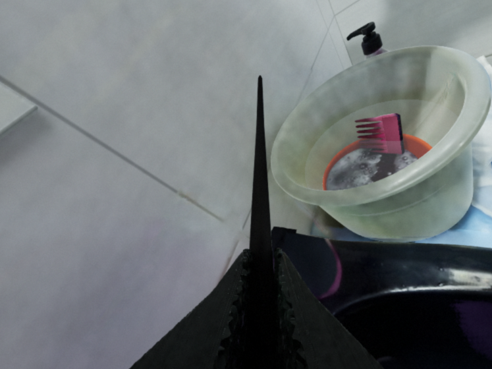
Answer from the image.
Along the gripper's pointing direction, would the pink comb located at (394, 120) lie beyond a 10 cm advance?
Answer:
yes
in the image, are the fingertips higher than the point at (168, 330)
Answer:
yes
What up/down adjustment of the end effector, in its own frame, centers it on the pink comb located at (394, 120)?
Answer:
up 4.2 cm
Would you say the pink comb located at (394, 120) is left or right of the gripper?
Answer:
right
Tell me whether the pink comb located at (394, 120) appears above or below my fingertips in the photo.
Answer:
above
